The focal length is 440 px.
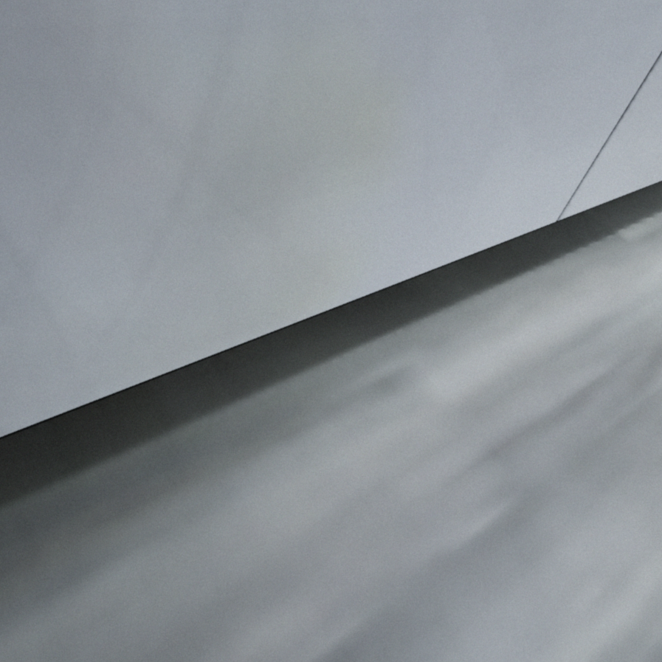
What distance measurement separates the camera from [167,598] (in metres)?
0.235

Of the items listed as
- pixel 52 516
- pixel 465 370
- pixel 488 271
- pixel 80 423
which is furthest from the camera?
pixel 488 271

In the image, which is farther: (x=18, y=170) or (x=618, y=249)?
(x=618, y=249)

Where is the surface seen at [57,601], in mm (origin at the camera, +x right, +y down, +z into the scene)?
(-140, 139, 230)

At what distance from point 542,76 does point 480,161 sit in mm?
41

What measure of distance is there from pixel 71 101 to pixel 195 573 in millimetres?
233

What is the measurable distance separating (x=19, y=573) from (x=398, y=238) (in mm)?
263

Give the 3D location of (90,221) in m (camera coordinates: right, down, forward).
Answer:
(-0.068, -0.031, 0.128)

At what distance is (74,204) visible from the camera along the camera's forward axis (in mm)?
122

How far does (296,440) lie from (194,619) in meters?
0.114

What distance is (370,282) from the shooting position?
23.2 cm

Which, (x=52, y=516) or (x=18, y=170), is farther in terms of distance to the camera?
(x=52, y=516)

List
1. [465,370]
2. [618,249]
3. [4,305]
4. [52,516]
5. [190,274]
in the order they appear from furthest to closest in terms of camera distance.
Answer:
[618,249] → [465,370] → [52,516] → [190,274] → [4,305]

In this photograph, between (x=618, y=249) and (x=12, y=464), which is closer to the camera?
(x=12, y=464)

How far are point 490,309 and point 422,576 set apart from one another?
242 mm

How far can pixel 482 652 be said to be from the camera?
0.767 feet

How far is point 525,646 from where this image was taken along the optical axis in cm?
23.8

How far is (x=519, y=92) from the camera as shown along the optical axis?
188 millimetres

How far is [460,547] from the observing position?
0.878 feet

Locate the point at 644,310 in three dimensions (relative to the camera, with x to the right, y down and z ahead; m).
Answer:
(0.315, -0.021, 0.431)

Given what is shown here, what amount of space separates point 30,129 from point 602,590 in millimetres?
348

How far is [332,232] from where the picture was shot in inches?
7.37

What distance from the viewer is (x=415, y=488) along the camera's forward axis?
0.946 ft
